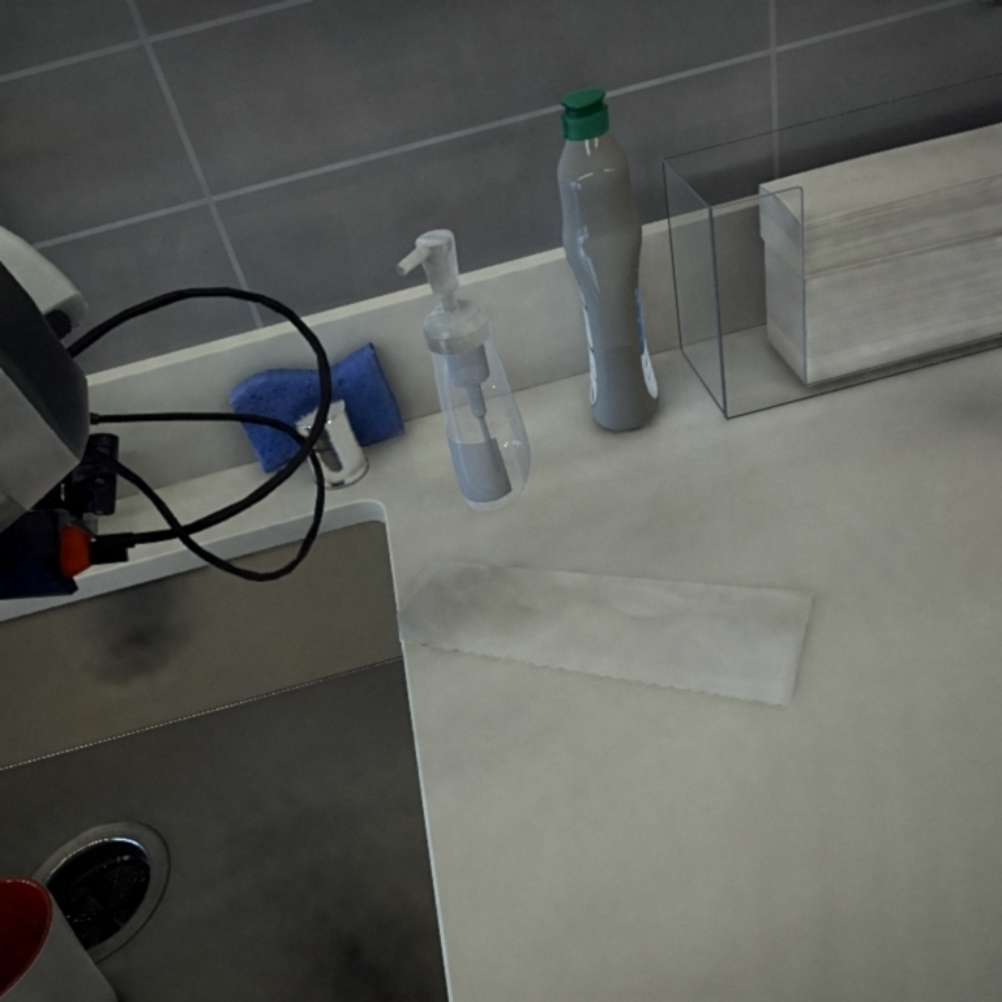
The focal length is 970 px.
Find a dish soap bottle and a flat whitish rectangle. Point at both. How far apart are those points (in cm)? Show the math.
Dish soap bottle: pixel (608, 198), depth ~ 60.9 cm
Flat whitish rectangle: pixel (496, 620), depth ~ 57.9 cm
Offset in the image plane ~ 27.0 cm
Depth offset = 60.9 - 57.9 = 3.0 cm
Total distance = sqrt(offset in the image plane**2 + depth offset**2) = sqrt(27.0**2 + 3.0**2) = 27.2 cm
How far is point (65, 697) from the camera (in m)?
0.770
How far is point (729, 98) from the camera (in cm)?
68.9
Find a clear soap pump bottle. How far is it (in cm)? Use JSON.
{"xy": [480, 401], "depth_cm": 62.5}
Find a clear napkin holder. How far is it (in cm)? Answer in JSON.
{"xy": [746, 358], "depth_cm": 66.7}
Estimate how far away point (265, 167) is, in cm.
66.1
